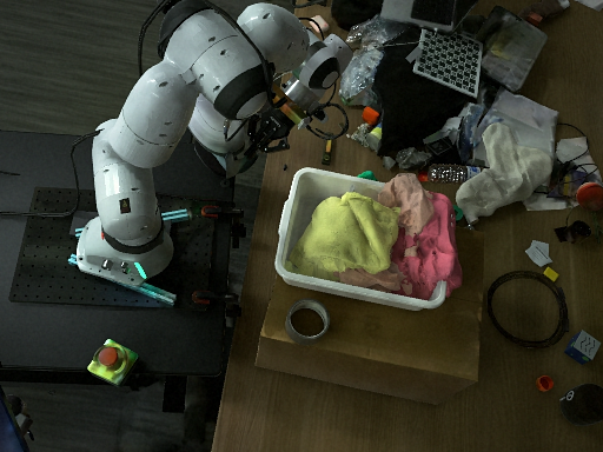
Between the calibration board located at (448, 62) and the pale peach fabric located at (406, 188), the one that lies farther from the camera is the calibration board.
Of the translucent case located at (514, 51) and the white plastic container located at (316, 191), the more remote from the camera is the translucent case.
The white cloth located at (486, 187) has a depth from the camera of 177 cm.
In camera coordinates, the black cloth located at (411, 119) has a depth of 182 cm.
Measured point to point, the calibration board located at (448, 62) and the pale peach fabric located at (406, 188) are 68 cm apart.
Checking point (484, 281) against point (70, 128), the one with less depth is point (484, 281).
